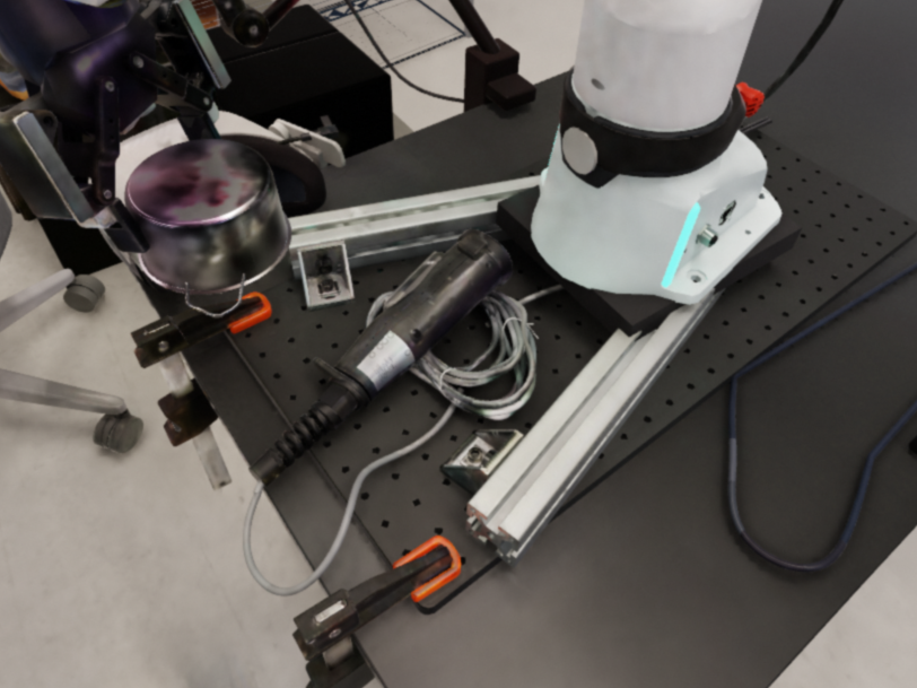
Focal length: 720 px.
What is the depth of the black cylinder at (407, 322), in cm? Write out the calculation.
True size ≈ 23.1 cm
Edges: (267, 448), (497, 242)
Size in the image = √((497 − 267)² + (448 − 242)²) = 309 px
Distance from the camera = focal length × true size / size in the image = 720 × 23.1 / 309 = 53.8 cm
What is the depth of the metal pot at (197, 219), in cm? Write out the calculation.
True size ≈ 7.8 cm
Edges: (150, 247), (279, 202)
Size in the image = √((279 − 150)² + (247 − 202)²) = 137 px
Distance from the camera = focal length × true size / size in the image = 720 × 7.8 / 137 = 41.0 cm
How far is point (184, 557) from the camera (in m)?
1.168
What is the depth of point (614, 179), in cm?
51.1
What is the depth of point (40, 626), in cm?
108.9
